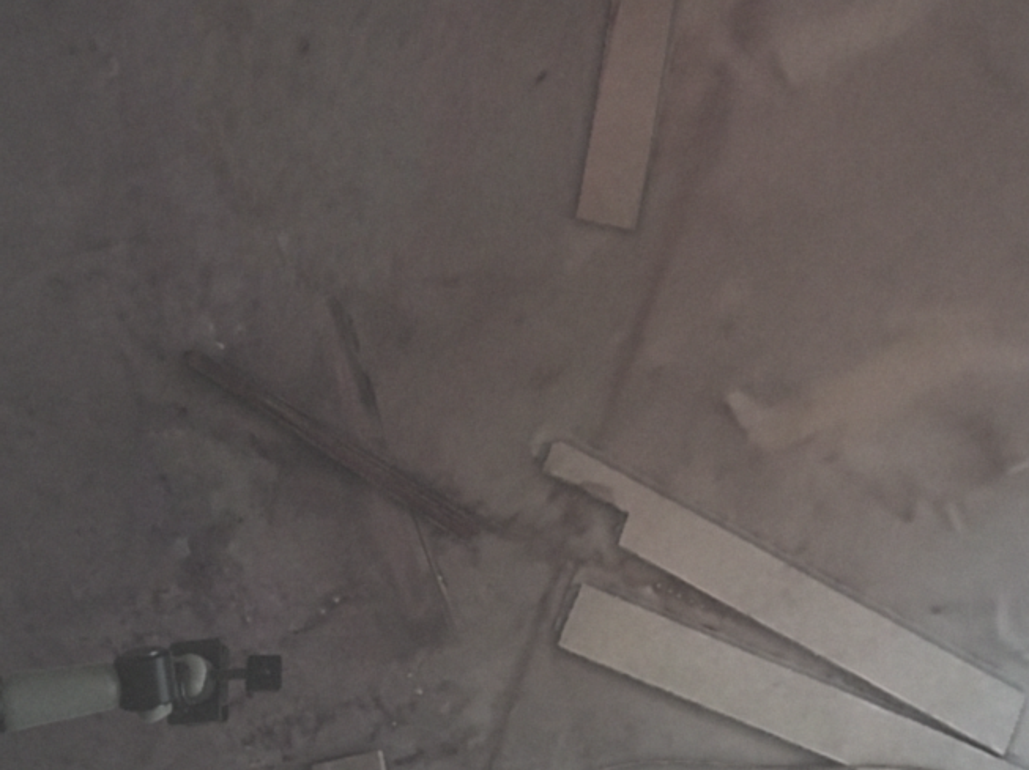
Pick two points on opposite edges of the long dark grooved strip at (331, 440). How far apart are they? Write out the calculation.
Physical size ≈ 47.2 cm
Edges: (193, 349), (474, 535)
Apparent size = sqrt((474 - 193)^2 + (535 - 349)^2) = 337 px
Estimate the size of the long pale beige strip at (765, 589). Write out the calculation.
Physical size ≈ 77.1 cm
Edges: (543, 467), (1014, 727)
Apparent size = sqrt((1014 - 543)^2 + (727 - 467)^2) = 538 px
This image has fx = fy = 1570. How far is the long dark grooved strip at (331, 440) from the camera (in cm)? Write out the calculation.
Depth = focal length * physical size / apparent size = 1570 * 47.2 / 337 = 219.9 cm
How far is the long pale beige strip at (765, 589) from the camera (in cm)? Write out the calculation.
Depth = focal length * physical size / apparent size = 1570 * 77.1 / 538 = 225.0 cm
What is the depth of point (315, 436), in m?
2.203
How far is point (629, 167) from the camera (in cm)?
238.2
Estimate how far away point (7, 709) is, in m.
1.701
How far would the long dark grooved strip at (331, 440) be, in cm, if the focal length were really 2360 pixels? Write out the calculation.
Depth = focal length * physical size / apparent size = 2360 * 47.2 / 337 = 330.5 cm
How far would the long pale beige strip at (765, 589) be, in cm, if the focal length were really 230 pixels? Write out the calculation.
Depth = focal length * physical size / apparent size = 230 * 77.1 / 538 = 33.0 cm
